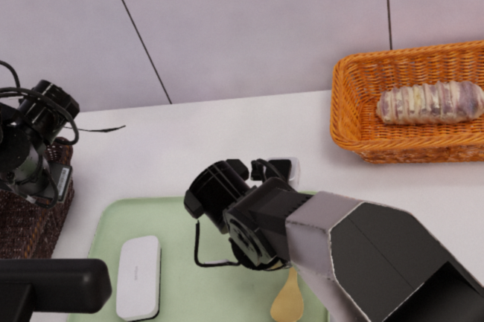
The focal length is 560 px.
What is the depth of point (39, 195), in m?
0.756
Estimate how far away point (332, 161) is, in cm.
89.5
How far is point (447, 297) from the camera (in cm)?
35.9
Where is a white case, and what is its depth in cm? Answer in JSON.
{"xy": [134, 277], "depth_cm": 81.8}
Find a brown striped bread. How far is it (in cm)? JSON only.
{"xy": [466, 94], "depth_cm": 83.7}
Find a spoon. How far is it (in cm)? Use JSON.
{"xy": [288, 303], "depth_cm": 71.6}
